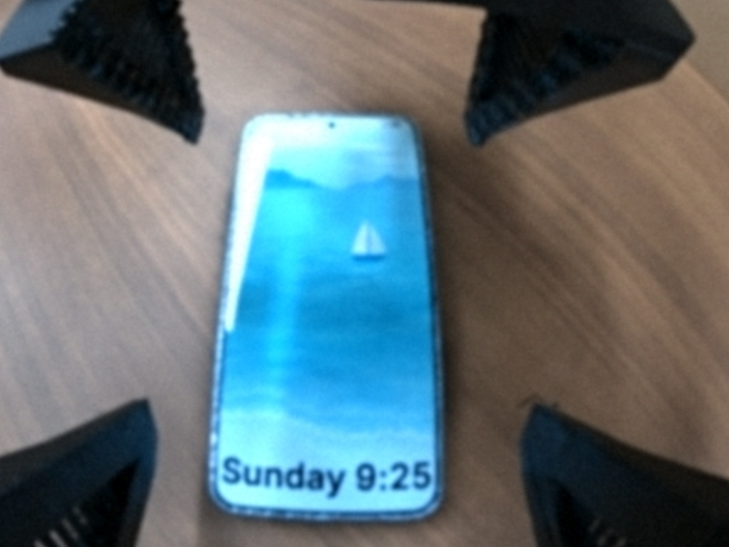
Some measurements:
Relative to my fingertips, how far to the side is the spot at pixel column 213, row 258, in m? Should be 0.05 metres to the left.
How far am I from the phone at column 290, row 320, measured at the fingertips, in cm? 4 centimetres from the fingertips.
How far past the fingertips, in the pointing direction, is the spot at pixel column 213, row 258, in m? Still 0.06 metres.
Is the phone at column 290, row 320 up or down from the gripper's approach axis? You'd move up.
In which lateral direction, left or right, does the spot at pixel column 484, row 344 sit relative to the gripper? Right, that's it.
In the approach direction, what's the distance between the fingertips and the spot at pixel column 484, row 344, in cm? Still 4 centimetres.
